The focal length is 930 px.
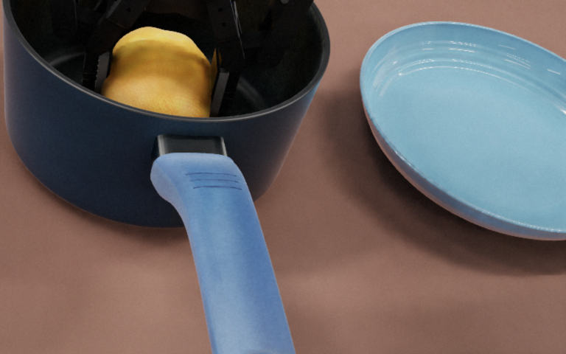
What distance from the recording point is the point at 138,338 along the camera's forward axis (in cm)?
44.0

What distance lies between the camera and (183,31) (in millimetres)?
586

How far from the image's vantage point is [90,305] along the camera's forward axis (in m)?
0.446

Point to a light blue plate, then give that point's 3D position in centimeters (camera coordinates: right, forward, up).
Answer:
[432, 88], at (10.3, 63.8, 6.1)

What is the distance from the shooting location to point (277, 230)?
51.3 centimetres

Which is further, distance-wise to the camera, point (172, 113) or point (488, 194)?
point (488, 194)

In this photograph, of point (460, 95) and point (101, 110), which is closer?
point (101, 110)

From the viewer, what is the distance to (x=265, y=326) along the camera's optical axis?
1.094ft

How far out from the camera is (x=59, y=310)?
440 mm

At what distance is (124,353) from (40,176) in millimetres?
108

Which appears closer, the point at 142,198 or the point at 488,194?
the point at 142,198

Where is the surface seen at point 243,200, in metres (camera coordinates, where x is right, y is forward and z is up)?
(-0.016, 0.383, -0.010)

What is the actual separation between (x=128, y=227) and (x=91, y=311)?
0.058 meters

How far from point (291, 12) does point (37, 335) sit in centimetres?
20.2

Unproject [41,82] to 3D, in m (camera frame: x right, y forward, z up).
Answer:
(-0.113, 0.434, 0.044)

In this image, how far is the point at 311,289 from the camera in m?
0.489

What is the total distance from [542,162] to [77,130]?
0.317m

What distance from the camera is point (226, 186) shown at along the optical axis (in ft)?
1.274
